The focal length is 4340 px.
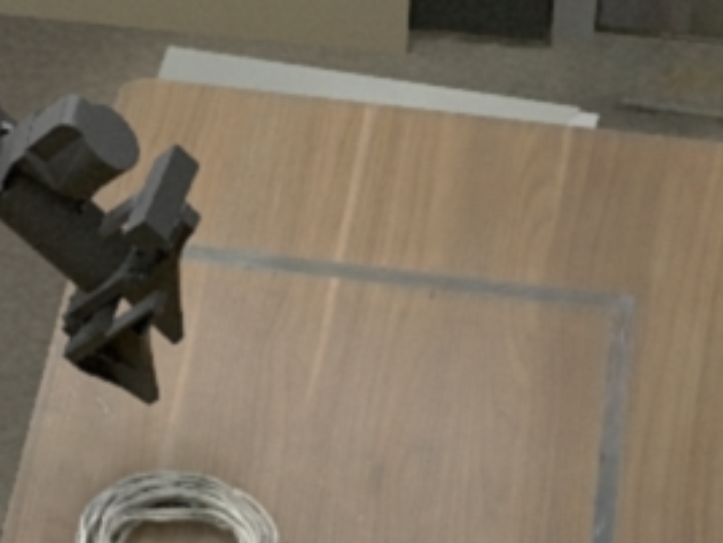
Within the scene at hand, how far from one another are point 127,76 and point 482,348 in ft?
5.405

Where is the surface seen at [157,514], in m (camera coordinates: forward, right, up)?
(3.400, -0.160, -0.190)

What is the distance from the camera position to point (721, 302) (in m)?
3.620

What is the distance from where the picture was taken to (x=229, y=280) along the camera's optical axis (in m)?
3.621

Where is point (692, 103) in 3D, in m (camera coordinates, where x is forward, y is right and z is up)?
(5.143, 0.392, 0.199)

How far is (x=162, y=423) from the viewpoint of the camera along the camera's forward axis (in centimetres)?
349.6

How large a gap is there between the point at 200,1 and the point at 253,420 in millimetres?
1733

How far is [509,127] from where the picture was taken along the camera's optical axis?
12.382 ft

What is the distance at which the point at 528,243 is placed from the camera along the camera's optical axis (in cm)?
366.6

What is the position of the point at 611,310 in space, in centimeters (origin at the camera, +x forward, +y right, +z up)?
(360.9, 20.8, -3.2)

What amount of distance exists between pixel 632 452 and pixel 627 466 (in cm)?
1.6

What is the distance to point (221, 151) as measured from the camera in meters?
3.740

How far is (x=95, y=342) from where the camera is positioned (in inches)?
128.74

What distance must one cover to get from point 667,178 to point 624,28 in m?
1.510

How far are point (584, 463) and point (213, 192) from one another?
0.438 metres

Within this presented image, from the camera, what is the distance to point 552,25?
5214mm

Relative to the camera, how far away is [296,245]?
365.5 cm
